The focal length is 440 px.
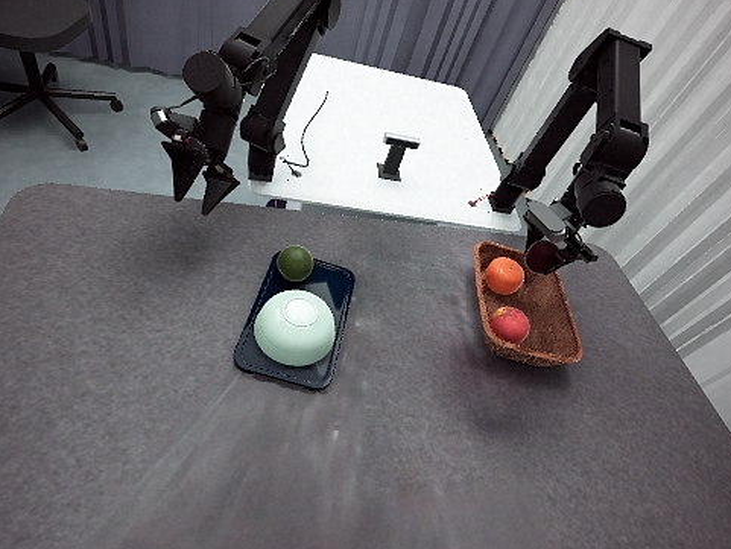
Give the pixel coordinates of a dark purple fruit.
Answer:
(537, 263)

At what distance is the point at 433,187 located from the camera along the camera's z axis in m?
1.145

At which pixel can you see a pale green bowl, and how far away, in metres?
(286, 323), 0.689 metres

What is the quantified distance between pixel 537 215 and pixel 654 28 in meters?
1.833

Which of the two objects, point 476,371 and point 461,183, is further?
point 461,183

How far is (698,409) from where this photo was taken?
900mm

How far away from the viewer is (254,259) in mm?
839

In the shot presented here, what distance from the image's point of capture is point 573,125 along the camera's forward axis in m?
0.925

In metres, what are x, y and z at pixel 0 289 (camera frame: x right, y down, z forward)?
(-0.554, 0.023, 0.665)

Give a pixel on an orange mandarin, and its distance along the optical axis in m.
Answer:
[512, 276], 0.902 m

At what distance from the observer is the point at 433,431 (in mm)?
709

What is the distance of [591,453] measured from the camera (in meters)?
0.763

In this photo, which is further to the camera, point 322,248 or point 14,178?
point 14,178

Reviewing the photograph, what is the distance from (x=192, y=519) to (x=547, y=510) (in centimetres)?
51.4

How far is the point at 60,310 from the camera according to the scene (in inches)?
26.31

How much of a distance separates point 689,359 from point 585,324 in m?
1.091

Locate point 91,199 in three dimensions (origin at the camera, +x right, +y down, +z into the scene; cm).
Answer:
(-51.5, -14.0, 82.4)

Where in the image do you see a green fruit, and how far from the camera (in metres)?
(298, 256), 0.779 metres

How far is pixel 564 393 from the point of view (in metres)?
0.833

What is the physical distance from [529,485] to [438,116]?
1.093 metres

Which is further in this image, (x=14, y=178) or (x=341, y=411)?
(x=14, y=178)
